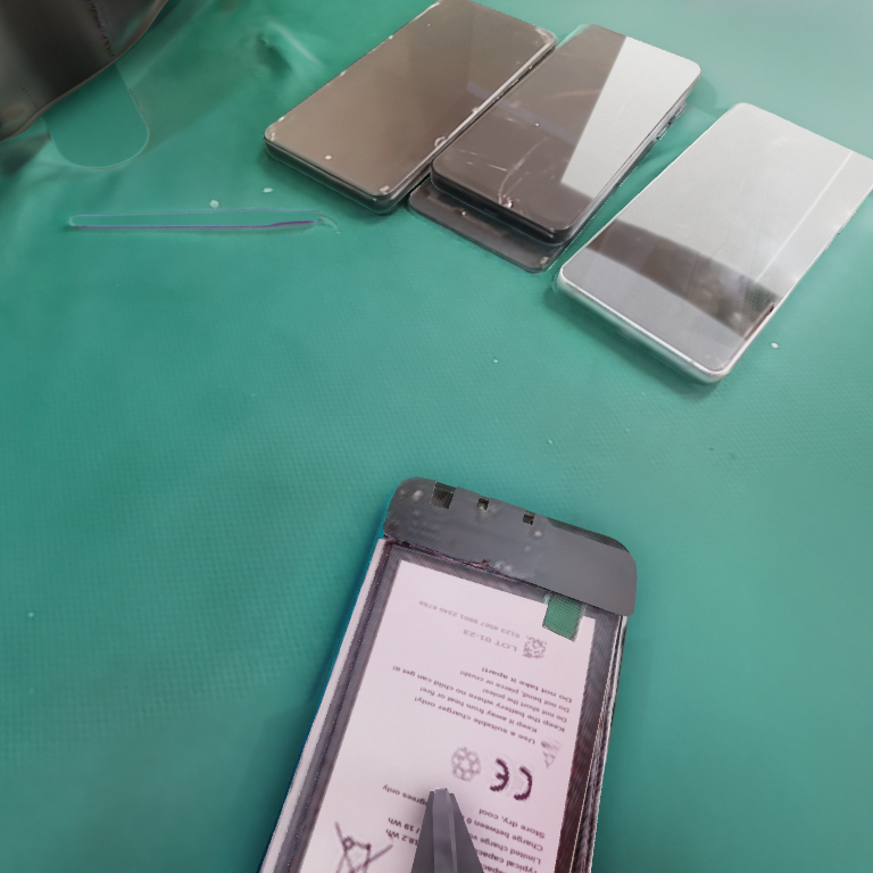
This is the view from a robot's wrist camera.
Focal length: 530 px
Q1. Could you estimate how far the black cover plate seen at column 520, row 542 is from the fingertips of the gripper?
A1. 64 millimeters

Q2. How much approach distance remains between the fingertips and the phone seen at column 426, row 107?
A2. 169 millimeters

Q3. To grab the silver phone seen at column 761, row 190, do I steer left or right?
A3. Right

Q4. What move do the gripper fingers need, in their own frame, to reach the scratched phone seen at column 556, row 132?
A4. Right: 62 millimeters, then up: 208 millimeters, then forward: 159 millimeters

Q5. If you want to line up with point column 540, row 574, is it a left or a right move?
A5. Right

